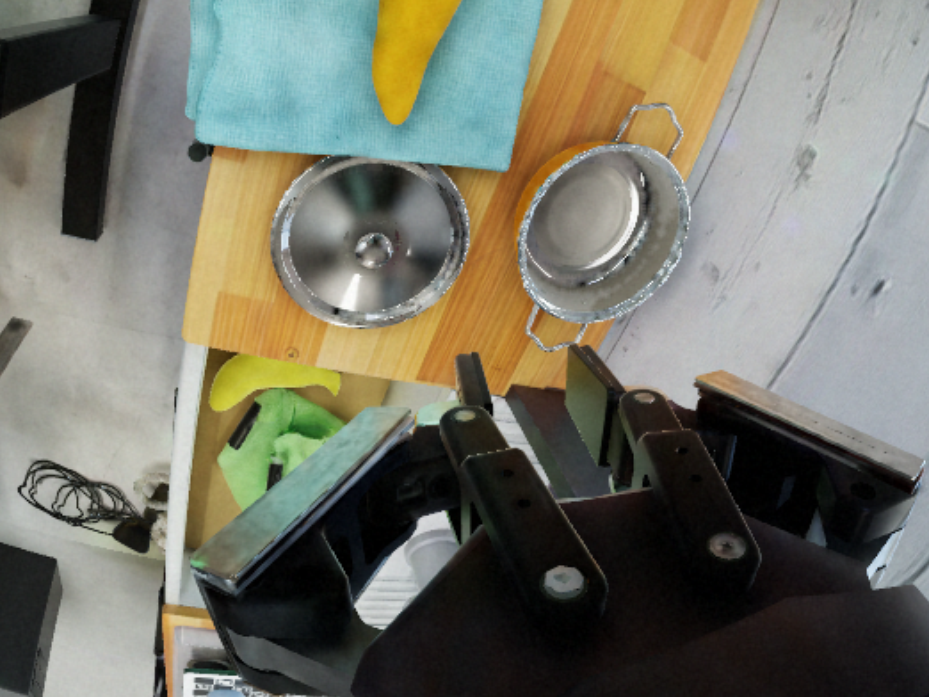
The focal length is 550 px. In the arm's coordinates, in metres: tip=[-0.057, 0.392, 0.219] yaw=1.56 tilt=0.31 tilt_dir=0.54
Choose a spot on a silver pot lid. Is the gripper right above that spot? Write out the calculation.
Silver pot lid: pixel (330, 216)
Where the gripper would land: (436, 221)
Offset right in the image ~ -0.051 m
Offset up in the image ~ 0.010 m
Image right, in the arm's axes = (cos(yaw), sin(yaw)) = (cos(1.56), sin(1.56)) = (0.011, 1.000)
Image up, in the arm's axes = (-sin(yaw), cos(yaw)) = (-1.000, 0.011)
Move = offset right * image right + offset up * image up = -0.051 * (0.011, 1.000) + 0.010 * (-1.000, 0.011) = (-0.011, -0.051) m
Goal = tip + move = (-0.057, 0.392) + (-0.011, -0.051) = (-0.068, 0.341) m
Length of the move = sqrt((-0.011)**2 + (-0.051)**2) = 0.052 m
Lined up (within 0.02 m)? 0.052 >= 0.02, so no
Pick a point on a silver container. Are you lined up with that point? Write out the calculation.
Silver container: pixel (620, 200)
Where the gripper would land: (436, 221)
Offset right in the image ~ 0.104 m
Offset up in the image ~ 0.001 m
Image right, in the arm's axes = (cos(yaw), sin(yaw)) = (cos(1.56), sin(1.56)) = (0.011, 1.000)
Image up, in the arm's axes = (-sin(yaw), cos(yaw)) = (-1.000, 0.011)
Move = offset right * image right + offset up * image up = 0.104 * (0.011, 1.000) + 0.001 * (-1.000, 0.011) = (0.000, 0.104) m
Goal = tip + move = (-0.057, 0.392) + (0.000, 0.104) = (-0.057, 0.496) m
Length of the move = sqrt(0.000**2 + 0.104**2) = 0.104 m
Lined up (within 0.02 m)? 0.104 >= 0.02, so no
